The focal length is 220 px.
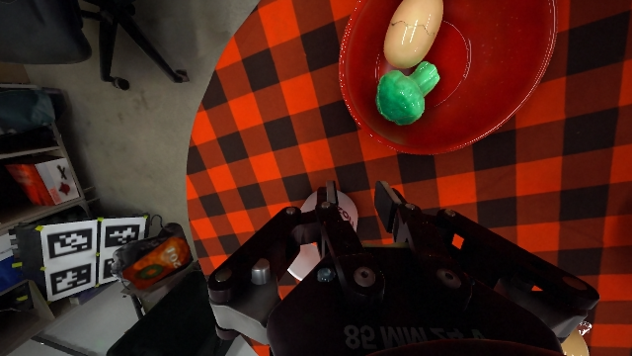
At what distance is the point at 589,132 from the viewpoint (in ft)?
0.714

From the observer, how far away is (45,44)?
64.7 centimetres

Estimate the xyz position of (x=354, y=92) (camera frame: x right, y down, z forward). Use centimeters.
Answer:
(3.9, -8.8, 22.2)

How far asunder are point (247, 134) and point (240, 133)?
0.011m

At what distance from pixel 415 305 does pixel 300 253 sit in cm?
22.3

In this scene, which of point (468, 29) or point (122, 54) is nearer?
point (468, 29)

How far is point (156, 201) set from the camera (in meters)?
1.456

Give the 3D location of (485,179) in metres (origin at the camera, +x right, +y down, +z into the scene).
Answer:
(0.201, 0.002, 0.255)

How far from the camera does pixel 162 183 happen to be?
4.549 ft

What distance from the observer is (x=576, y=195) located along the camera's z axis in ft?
0.784

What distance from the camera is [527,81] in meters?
0.175

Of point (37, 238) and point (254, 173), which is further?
point (37, 238)

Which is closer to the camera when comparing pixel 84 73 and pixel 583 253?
pixel 583 253

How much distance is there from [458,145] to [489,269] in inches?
5.43

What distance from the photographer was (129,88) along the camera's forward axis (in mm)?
1197

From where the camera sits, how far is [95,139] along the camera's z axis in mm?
1395

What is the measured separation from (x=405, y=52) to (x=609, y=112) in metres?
0.210
